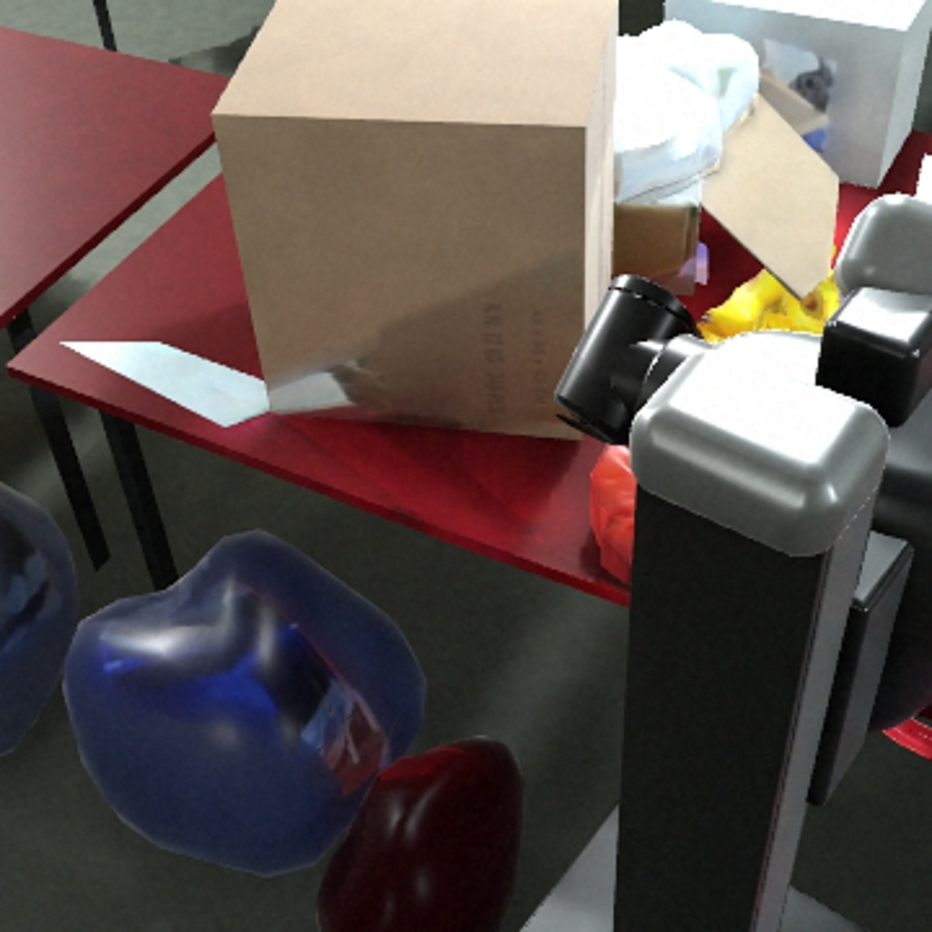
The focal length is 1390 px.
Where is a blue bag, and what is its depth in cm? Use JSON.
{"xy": [247, 648], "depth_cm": 217.2}
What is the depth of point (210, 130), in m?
2.778
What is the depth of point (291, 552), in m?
2.365
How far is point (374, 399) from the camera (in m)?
2.078
